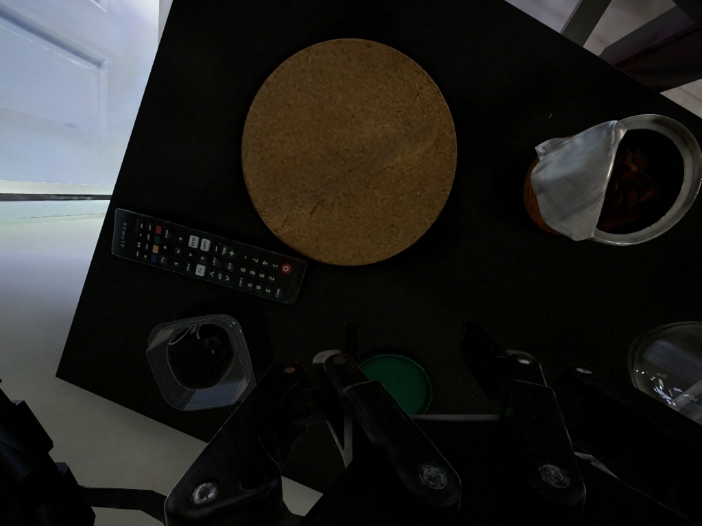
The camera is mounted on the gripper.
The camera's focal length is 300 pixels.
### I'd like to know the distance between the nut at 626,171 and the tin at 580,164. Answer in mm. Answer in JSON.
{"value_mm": 62}

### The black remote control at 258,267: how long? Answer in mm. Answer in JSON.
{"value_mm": 171}

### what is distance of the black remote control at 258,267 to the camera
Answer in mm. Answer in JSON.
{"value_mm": 265}

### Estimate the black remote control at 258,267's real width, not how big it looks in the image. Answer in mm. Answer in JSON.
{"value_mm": 42}

